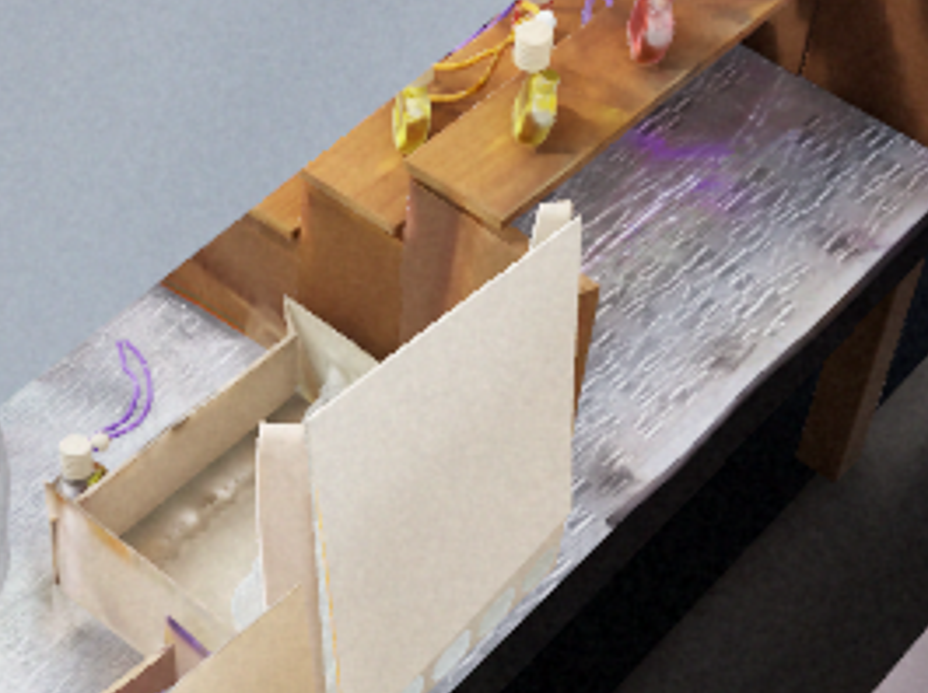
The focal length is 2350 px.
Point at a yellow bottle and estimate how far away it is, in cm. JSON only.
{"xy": [537, 110], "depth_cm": 125.8}
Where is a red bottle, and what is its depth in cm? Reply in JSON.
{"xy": [646, 33], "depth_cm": 130.9}
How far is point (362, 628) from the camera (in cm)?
118.8
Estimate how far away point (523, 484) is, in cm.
125.8
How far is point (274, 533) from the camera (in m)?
1.139
